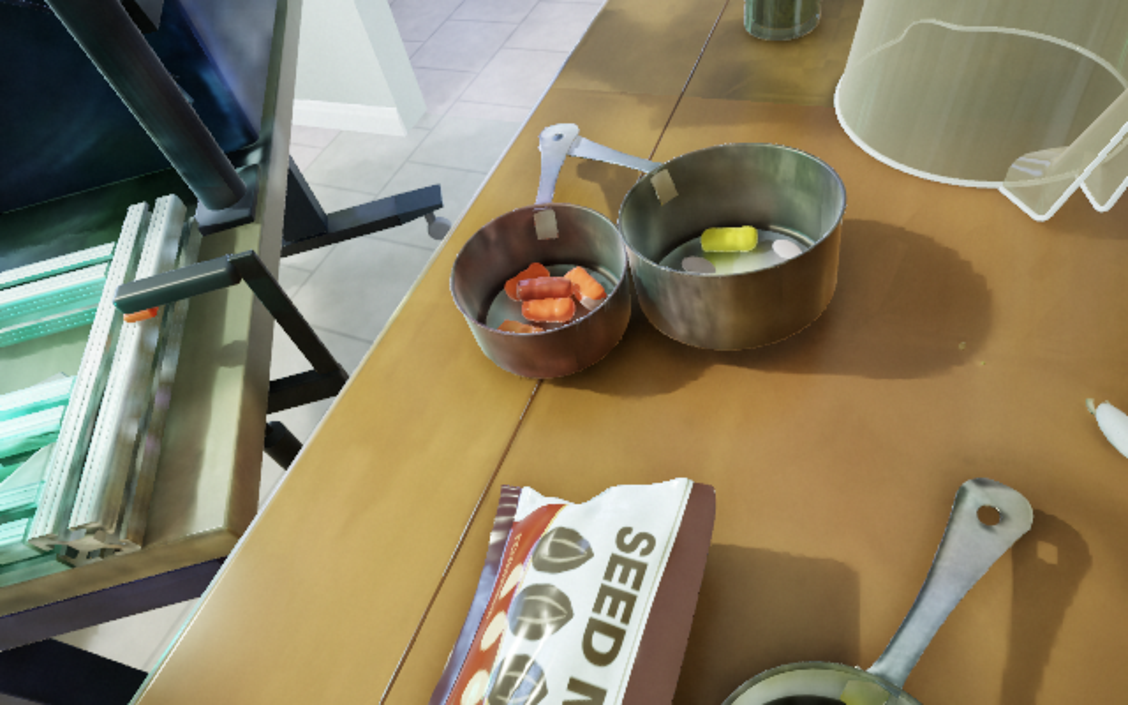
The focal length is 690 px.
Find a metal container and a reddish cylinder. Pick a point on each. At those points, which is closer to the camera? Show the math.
Metal container: at (963, 540), depth ~ 19.6 cm
Reddish cylinder: at (533, 286), depth ~ 29.2 cm
Depths: 19.6 < 29.2
Closer: metal container
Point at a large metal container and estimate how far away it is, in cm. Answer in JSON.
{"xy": [728, 196], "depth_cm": 30.3}
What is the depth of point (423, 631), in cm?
22.6
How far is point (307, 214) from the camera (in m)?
1.512
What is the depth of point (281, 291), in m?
0.448
